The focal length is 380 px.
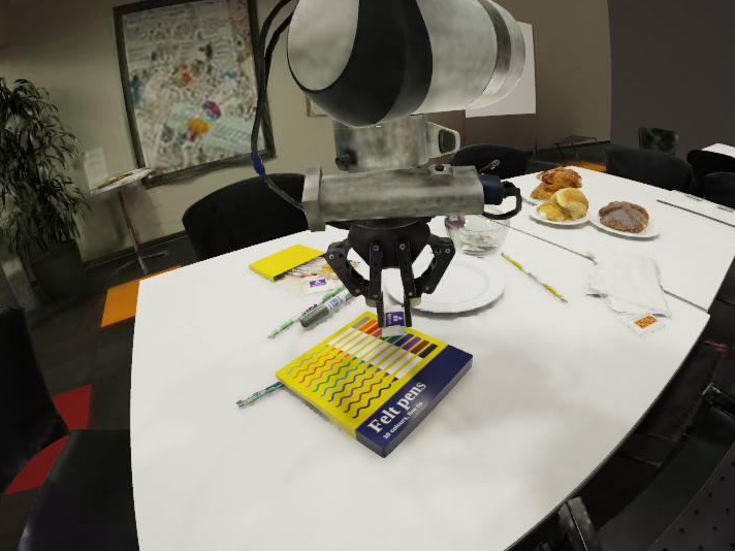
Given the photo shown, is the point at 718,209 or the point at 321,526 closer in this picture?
the point at 321,526

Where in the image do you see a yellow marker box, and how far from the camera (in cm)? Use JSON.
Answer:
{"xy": [369, 393], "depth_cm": 37.2}

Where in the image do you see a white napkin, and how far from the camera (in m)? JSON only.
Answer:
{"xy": [639, 274], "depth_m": 0.538}

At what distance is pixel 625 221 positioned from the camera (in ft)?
2.287

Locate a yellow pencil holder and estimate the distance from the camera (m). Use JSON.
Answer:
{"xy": [269, 263], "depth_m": 0.701}

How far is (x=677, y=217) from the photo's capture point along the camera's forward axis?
2.518 ft

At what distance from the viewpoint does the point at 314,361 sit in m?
0.429

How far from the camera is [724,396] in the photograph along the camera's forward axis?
0.246 m

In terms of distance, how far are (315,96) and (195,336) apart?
44.3cm

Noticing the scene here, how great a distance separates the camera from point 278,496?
288mm

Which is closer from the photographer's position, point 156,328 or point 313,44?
point 313,44

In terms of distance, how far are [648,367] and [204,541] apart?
1.647 feet

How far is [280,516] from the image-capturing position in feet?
0.887

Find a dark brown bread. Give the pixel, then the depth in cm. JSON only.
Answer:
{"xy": [631, 220], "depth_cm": 69.3}

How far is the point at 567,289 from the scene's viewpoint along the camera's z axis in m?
0.539

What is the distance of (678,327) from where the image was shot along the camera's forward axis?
410mm

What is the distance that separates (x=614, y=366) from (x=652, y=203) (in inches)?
31.12

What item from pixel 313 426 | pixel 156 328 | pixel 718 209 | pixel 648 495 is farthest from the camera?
pixel 718 209

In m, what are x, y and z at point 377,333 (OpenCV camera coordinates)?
(0.012, 0.072, 0.463)

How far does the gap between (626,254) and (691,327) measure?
0.234 meters

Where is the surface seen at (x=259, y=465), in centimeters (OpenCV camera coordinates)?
(-10.2, 18.1, 32.0)
